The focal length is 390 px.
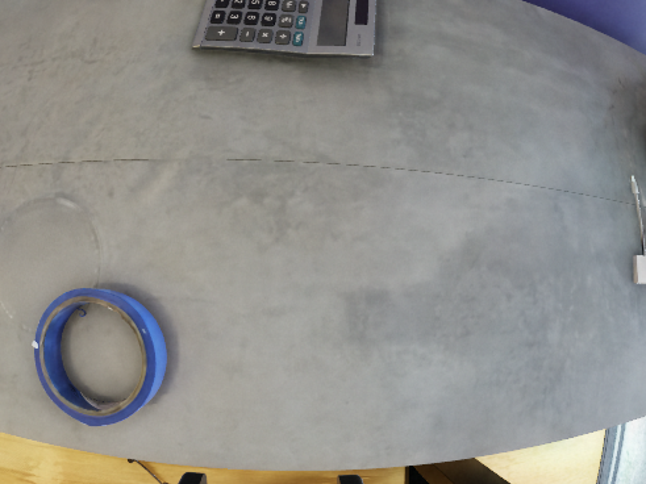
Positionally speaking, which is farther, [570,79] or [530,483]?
[530,483]

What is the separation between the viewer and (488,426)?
0.27m

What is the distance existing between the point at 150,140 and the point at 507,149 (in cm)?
28.5

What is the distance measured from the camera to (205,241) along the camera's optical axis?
0.26 m

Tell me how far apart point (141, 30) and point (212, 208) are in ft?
0.58

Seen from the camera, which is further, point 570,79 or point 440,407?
point 570,79

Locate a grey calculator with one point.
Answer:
[245,21]

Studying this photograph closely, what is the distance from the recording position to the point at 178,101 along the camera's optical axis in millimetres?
272

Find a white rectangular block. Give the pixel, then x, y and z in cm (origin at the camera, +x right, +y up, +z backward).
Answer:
(641, 276), at (32.0, -2.9, -30.3)

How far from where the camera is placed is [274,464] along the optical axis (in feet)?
0.80

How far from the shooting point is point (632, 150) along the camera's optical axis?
0.33 m

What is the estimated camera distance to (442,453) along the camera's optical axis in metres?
0.26

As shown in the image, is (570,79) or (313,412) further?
(570,79)

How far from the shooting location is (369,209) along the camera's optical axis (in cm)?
27.9

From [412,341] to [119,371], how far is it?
8.27 inches

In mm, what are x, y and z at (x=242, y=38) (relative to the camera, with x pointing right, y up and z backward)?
(-59, 159, -274)

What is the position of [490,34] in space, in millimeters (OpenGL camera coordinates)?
(164, 200, -322)

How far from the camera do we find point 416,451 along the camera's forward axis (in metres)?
0.26

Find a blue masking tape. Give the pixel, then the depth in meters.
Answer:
(45, 363), 0.211 meters

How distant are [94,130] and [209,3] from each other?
5.63 inches
